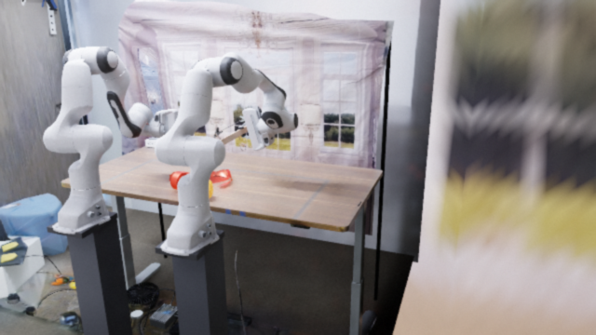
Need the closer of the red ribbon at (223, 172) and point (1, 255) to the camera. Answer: red ribbon at (223, 172)
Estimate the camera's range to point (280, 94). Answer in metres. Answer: 2.2
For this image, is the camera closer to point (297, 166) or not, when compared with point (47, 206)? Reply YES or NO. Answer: YES
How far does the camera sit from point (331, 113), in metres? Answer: 2.6
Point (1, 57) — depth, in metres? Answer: 3.3
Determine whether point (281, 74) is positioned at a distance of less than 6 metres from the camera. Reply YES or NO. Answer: YES
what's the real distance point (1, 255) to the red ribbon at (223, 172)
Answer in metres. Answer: 1.7
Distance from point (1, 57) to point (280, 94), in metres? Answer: 2.3
